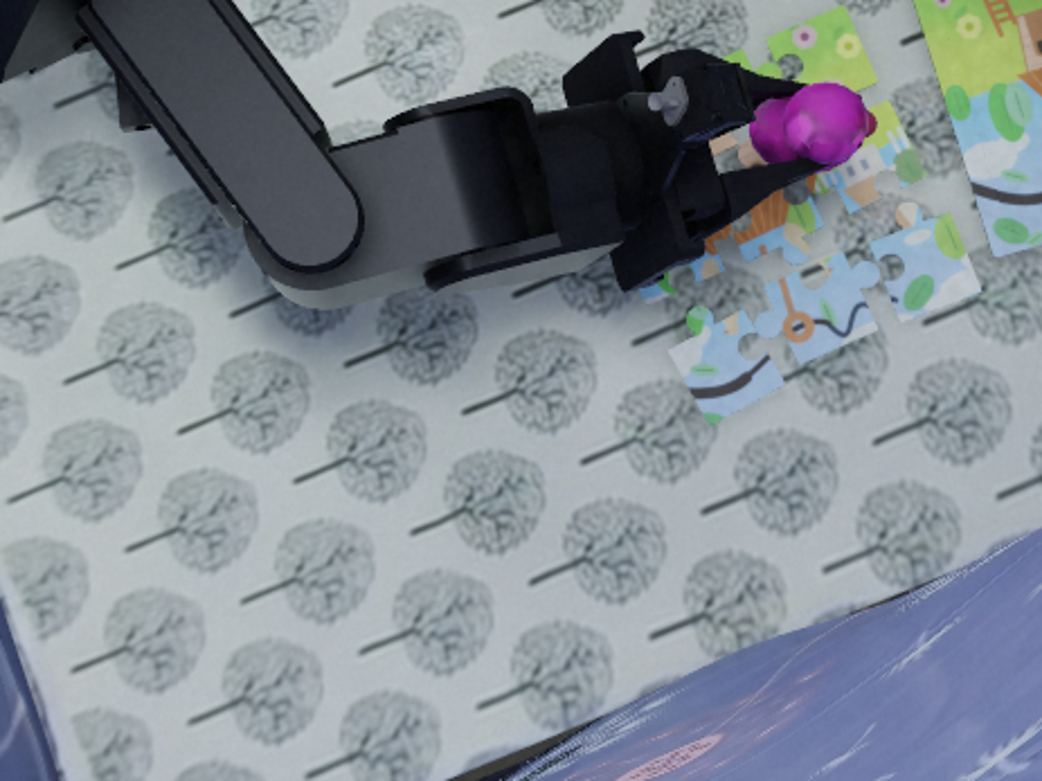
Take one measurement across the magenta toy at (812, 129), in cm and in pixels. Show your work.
Actual size ~ 5.5 cm
Opposite edges: (754, 150), (868, 110)
Apparent size = sqrt((868 - 754)**2 + (150 - 110)**2) = 121 px
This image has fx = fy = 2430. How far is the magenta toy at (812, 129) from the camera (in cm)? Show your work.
Distance = focal length * actual size / apparent size = 2430 * 5.5 / 121 = 110.5 cm
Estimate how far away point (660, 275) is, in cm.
105.2
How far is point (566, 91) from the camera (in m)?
1.088
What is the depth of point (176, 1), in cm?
99.3
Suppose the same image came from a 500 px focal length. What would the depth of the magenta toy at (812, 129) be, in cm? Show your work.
Distance = focal length * actual size / apparent size = 500 * 5.5 / 121 = 22.7 cm
